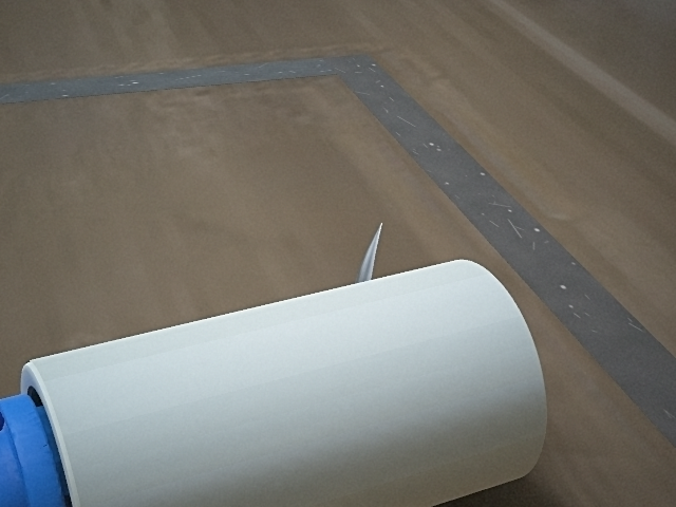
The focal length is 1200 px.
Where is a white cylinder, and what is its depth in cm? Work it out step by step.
Position in the image: (277, 406)
Endpoints: (78, 494), (524, 322)
Span in the image = √((524 - 78)² + (494 - 322)²) = 478 px
Actual span ≈ 9.5 cm
Depth = focal length × actual span / span in the image = 1200 × 9.5 / 478 = 23.8 cm
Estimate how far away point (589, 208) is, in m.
0.405
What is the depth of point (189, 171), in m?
0.428
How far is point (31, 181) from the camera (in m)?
0.420
